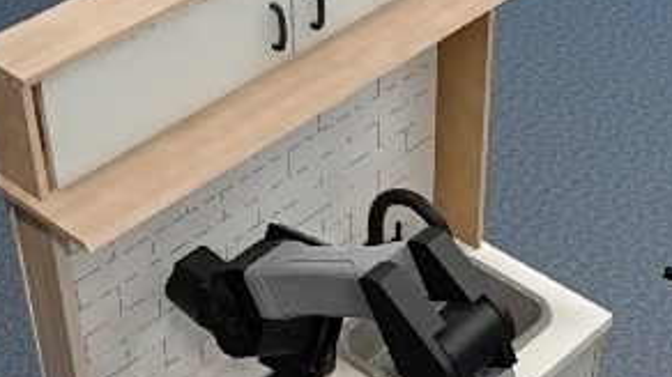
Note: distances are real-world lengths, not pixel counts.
- Euclidean distance the spot at pixel column 231, row 295 to the spot at pixel column 127, row 93: 22 centimeters
- Euclidean distance the spot at pixel column 611, row 178 to the spot at pixel column 613, row 373: 55 centimeters
- Euclidean distance the spot at pixel column 47, row 162 to the spot at pixel column 247, row 58: 21 centimeters
- front-most of the spot at pixel column 613, row 373, the spot at pixel column 247, row 58: The spot at pixel column 247, row 58
- proximity winner the spot at pixel column 611, row 178 vs the spot at pixel column 136, row 162: The spot at pixel column 136, row 162
- the spot at pixel column 127, row 93 depth estimate: 135 centimeters
- measured depth of the spot at pixel column 47, row 162: 137 centimeters
